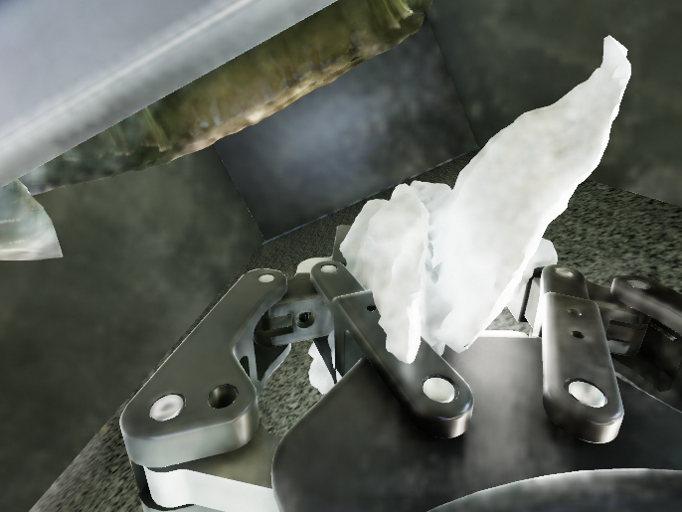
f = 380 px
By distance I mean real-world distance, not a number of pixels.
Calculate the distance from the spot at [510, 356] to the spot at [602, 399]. 0.8 inches
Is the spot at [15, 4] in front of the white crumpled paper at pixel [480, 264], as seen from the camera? yes
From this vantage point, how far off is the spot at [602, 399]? 2.7 inches
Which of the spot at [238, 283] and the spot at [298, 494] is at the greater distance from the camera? the spot at [238, 283]
